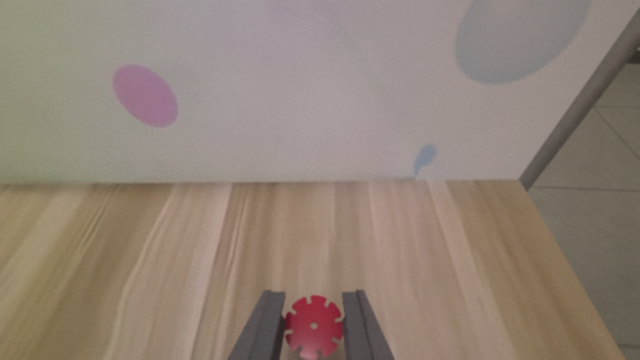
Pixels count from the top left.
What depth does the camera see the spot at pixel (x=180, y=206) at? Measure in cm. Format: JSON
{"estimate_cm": 30.4}

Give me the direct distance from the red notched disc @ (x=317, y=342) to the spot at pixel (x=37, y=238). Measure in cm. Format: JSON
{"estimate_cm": 28.2}

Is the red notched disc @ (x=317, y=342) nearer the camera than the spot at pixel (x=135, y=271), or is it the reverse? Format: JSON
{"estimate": "red notched disc @ (x=317, y=342)"}

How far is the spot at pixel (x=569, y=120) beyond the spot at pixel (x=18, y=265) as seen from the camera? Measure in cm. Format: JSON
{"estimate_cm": 6.7}

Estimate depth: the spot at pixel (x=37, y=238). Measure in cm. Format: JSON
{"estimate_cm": 28.1}

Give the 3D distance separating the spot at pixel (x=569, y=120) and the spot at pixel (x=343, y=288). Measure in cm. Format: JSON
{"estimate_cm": 30.1}

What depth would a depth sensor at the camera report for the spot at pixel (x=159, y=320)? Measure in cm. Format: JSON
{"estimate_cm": 23.3}

